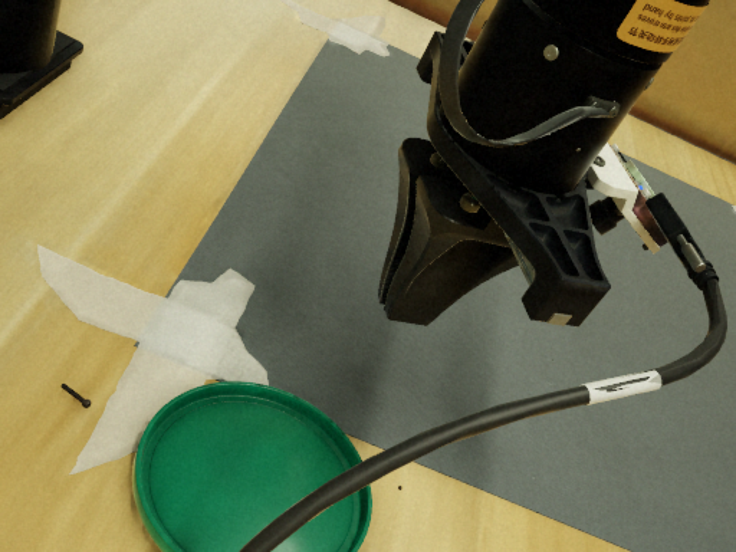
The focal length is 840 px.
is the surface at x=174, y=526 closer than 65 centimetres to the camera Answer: Yes
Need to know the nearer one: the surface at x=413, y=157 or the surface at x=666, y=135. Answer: The surface at x=413, y=157
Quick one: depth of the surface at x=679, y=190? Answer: 66.9 centimetres
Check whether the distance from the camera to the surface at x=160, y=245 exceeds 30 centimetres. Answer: Yes
